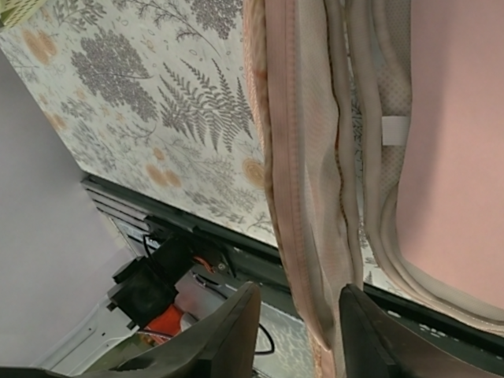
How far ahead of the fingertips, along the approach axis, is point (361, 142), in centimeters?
16.8 centimetres
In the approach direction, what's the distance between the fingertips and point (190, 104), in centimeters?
27.3 centimetres
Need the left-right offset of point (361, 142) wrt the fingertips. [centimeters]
4.8 centimetres right
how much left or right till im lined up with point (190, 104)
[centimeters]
11.3 centimetres left
